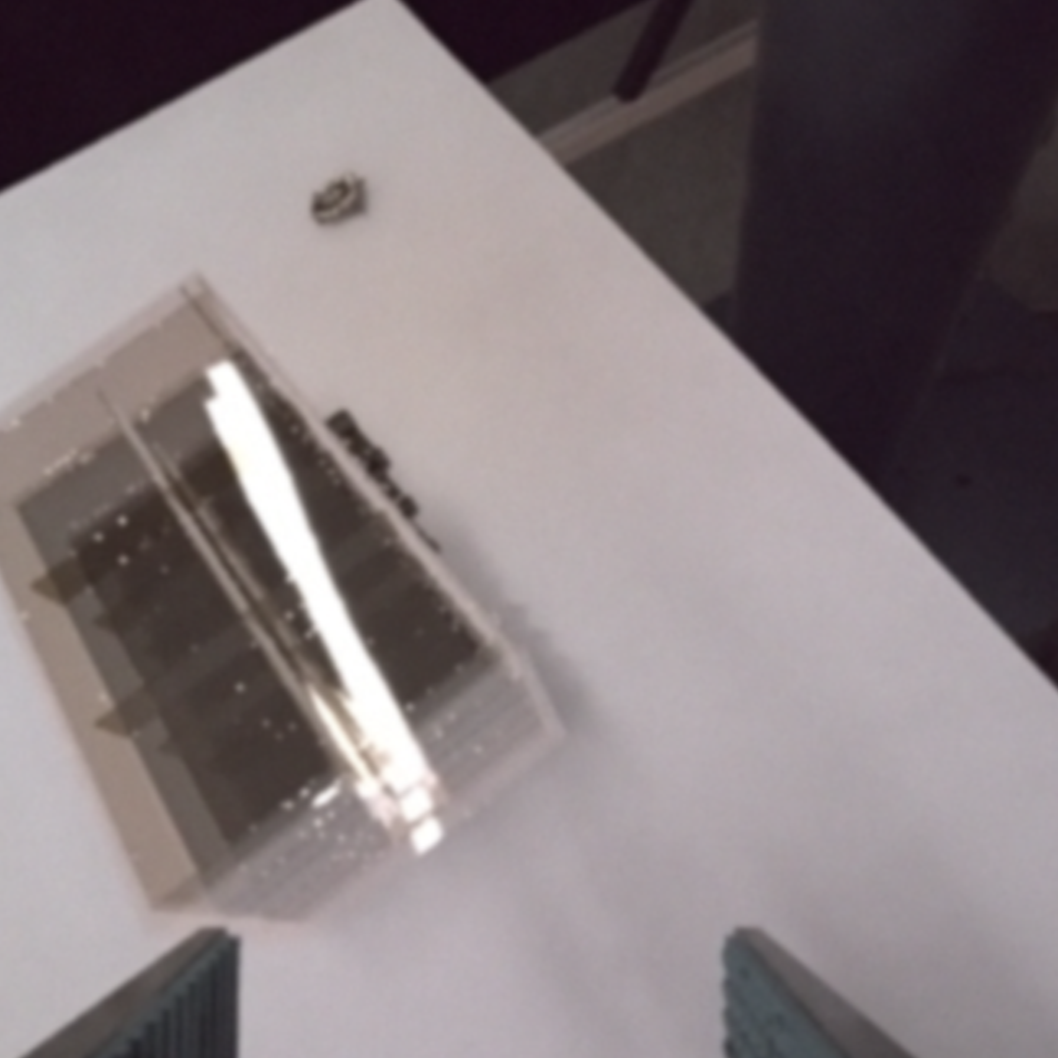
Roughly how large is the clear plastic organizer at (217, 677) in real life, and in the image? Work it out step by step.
Real size ≈ 24.4 cm
Edge pixels: (40, 378), (393, 874)
Size in pixels = √((393 − 40)² + (874 − 378)²) = 609 px
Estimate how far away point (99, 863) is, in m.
0.327
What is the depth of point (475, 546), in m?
0.354
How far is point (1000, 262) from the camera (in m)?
1.110
